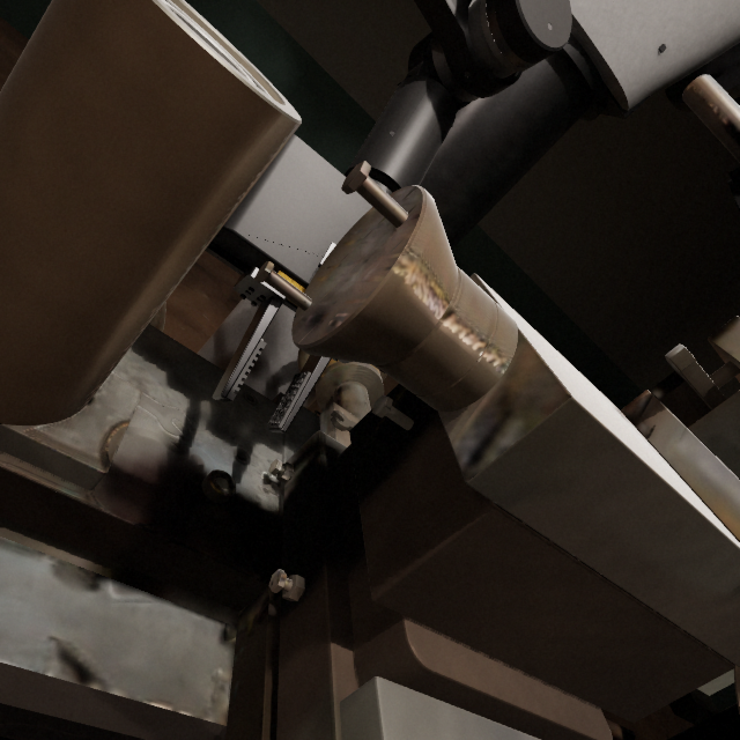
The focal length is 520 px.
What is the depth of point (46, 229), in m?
0.19
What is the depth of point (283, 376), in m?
0.70
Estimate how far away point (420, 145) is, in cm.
35.0
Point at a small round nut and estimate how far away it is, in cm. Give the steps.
Location: (220, 491)
Edge pixels: (207, 498), (230, 475)
Size in the image = sqrt((230 - 207)**2 + (498 - 475)**2) = 33 px
Actual size ~ 1.9 cm
Distance = focal length * actual size / size in the image = 520 * 1.9 / 33 = 29.9 cm
